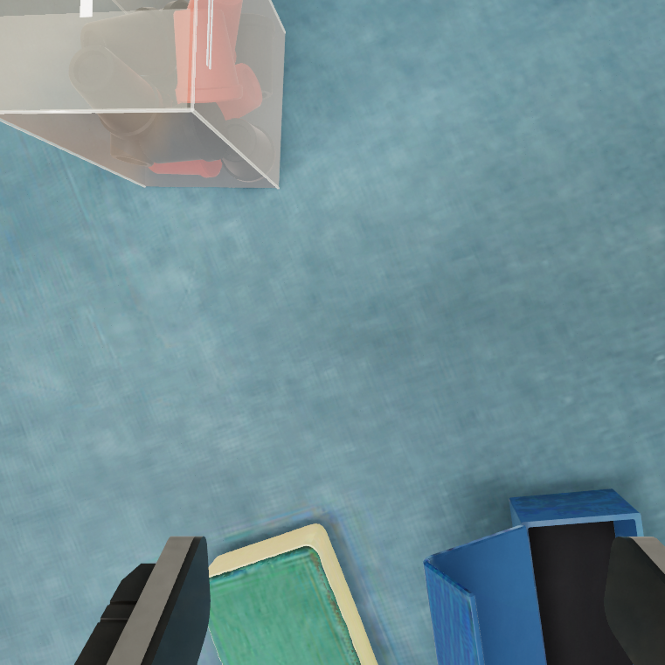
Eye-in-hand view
In this picture, how far from the camera is point (467, 576), in cm? -> around 22.4 cm
distance camera point (137, 656)
Report lengths in cm. -> around 7.9 cm
Tell me the distance from the viewpoint to point (454, 599). Report lengths in cm. -> around 19.6 cm
Which is nearer in depth, point (131, 642) or point (277, 653)? -> point (131, 642)
